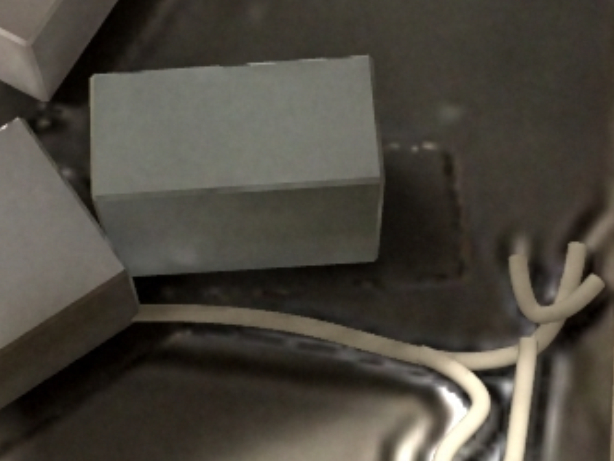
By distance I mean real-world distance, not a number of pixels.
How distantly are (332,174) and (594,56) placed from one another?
0.06m

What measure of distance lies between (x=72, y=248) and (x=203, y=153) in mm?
21

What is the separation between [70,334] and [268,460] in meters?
0.03

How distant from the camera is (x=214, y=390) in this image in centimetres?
21.7

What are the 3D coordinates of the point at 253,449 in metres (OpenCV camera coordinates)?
(-0.007, 0.028, 0.214)

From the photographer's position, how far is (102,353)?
219 mm

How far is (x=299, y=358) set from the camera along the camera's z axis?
218mm

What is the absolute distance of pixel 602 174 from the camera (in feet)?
0.75

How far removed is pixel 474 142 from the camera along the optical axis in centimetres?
23.0

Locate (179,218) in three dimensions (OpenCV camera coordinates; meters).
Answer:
(-0.016, -0.001, 0.205)

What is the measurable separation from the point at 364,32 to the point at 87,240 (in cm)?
5.6

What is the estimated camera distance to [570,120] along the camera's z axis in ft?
0.76

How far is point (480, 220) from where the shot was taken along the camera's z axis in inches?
8.89

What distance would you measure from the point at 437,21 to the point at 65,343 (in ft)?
0.24

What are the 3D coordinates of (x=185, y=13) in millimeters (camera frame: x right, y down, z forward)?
(-18, -32, 239)

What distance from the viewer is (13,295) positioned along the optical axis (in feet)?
0.67

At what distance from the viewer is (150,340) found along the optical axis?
21.9cm
